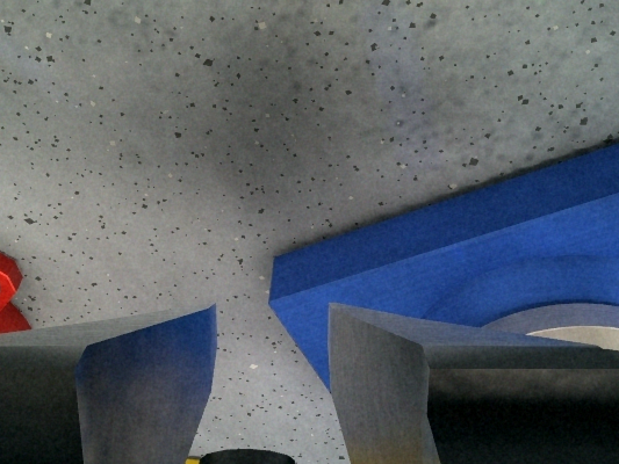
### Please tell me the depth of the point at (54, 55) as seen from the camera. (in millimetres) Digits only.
222

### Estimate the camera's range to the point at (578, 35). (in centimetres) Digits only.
21.2

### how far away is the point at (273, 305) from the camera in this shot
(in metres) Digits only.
0.245

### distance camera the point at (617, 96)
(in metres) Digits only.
0.223

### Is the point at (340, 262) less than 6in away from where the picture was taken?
No

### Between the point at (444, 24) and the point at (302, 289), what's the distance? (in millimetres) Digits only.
85

